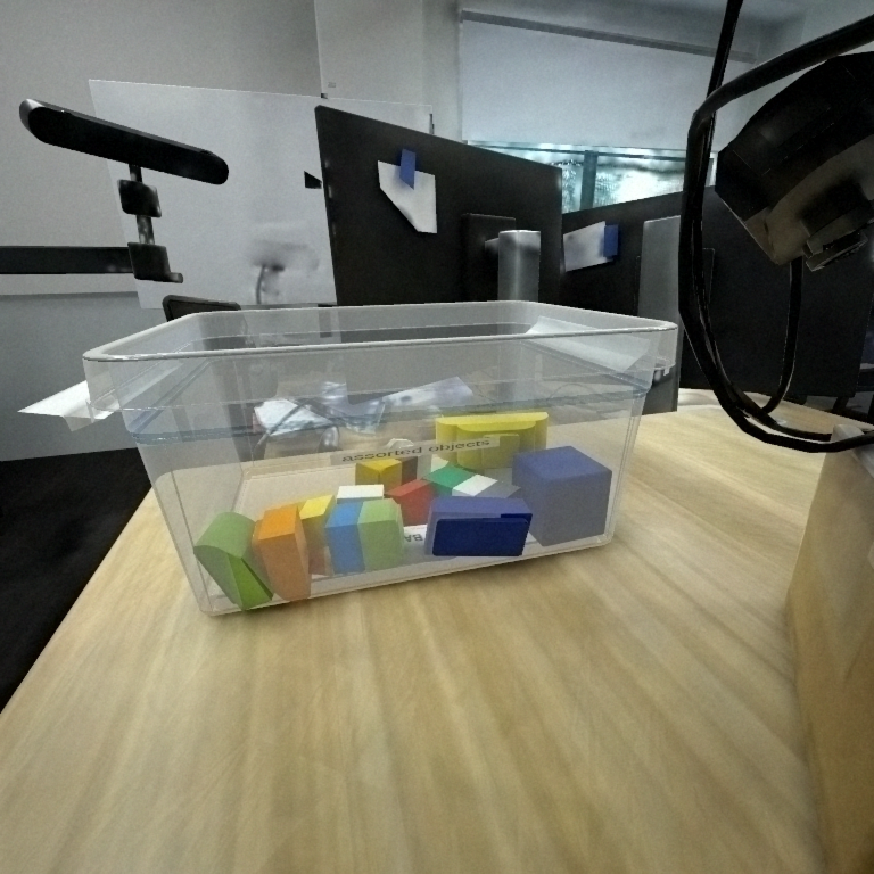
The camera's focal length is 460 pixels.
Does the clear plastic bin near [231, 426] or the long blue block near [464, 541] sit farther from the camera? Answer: Farther: the long blue block
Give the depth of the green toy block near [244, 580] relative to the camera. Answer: Its depth is about 250 mm.
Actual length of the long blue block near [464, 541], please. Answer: around 59 mm
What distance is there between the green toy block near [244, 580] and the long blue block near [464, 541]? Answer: Roughly 127 mm in a straight line.
